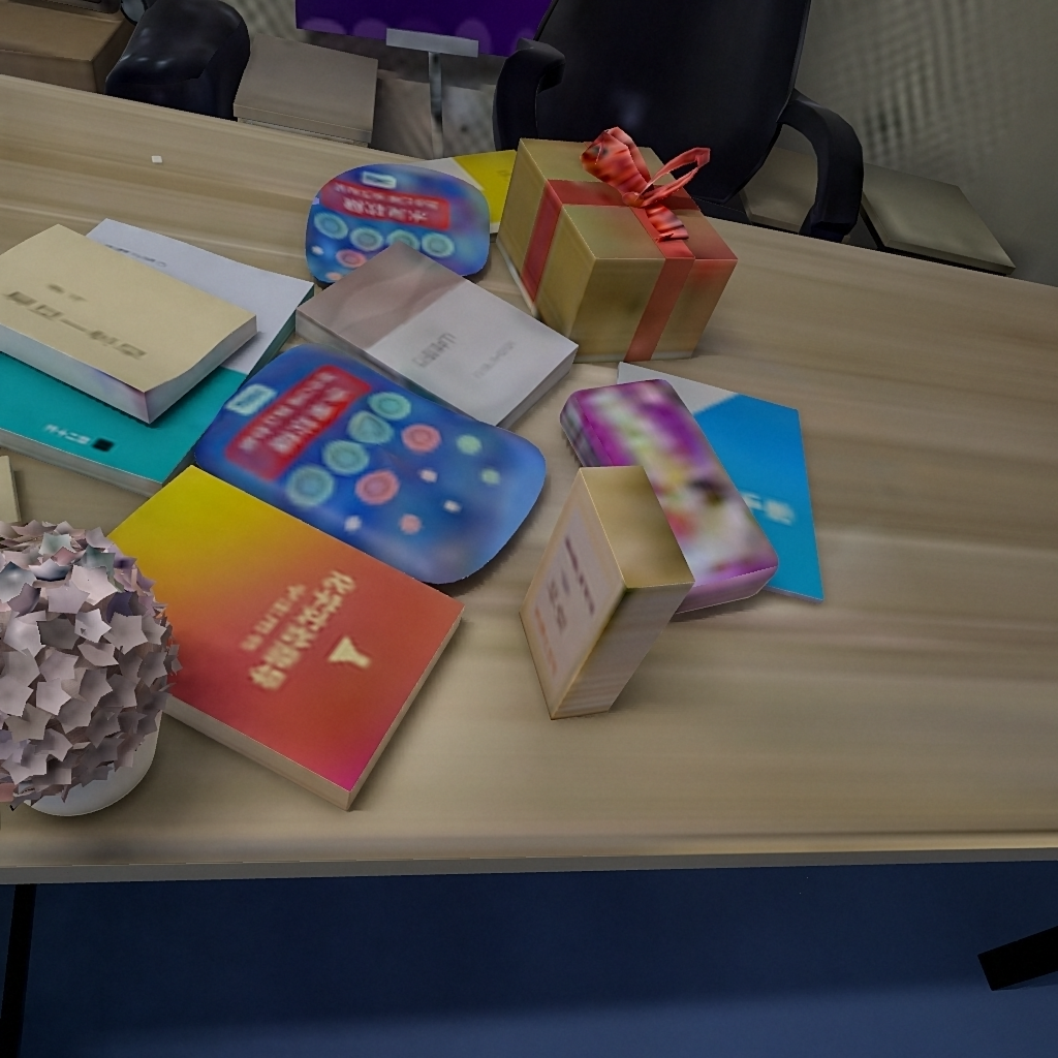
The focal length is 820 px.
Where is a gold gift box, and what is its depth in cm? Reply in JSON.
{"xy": [574, 216], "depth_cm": 75.3}
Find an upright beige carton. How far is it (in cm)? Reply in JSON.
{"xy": [574, 622], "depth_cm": 50.9}
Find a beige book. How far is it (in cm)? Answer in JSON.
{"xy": [99, 335], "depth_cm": 62.0}
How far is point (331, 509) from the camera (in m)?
0.596
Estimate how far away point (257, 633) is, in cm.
51.4
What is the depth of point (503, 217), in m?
0.887
